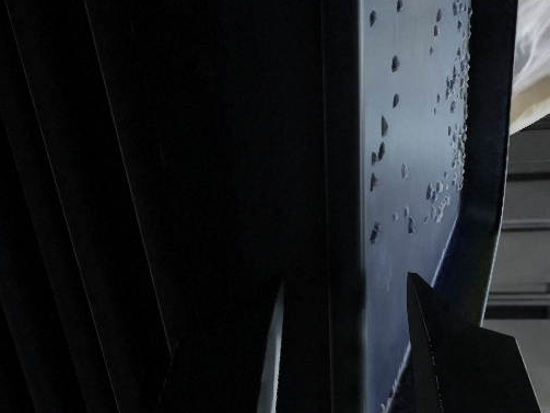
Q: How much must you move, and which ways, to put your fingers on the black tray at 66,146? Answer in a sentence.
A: The TCP reaches the black tray at 66,146 after a tool-frame translation of 4.9 cm left, 2.4 cm up and 0.5 cm forward.
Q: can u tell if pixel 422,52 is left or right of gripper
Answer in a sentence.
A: Compared with the jaws, pixel 422,52 is off to the right.
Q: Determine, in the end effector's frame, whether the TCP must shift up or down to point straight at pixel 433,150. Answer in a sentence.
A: In the tool frame, pointing straight at pixel 433,150 requires the gripper to move down.
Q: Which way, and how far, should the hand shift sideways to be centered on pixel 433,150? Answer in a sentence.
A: Seen from the wrist camera, pixel 433,150 is offset from the fingertips by 4.3 cm right.
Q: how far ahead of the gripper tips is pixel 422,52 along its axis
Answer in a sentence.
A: Measured along the approach axis, the fingertips are short of pixel 422,52 by 21.9 cm.
